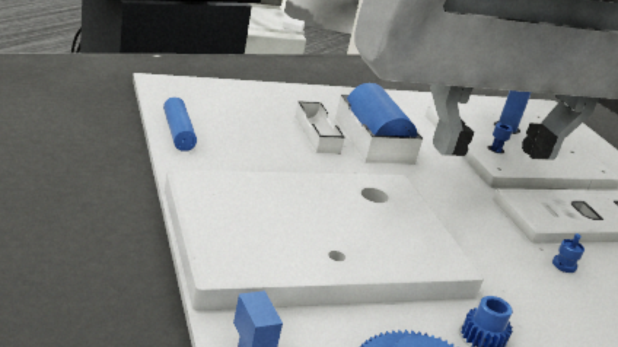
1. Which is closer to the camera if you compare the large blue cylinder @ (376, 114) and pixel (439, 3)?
Pixel (439, 3)
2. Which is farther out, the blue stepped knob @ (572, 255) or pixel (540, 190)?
Pixel (540, 190)
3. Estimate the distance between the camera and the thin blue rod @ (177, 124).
45.8 centimetres
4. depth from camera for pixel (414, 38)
36.3 centimetres
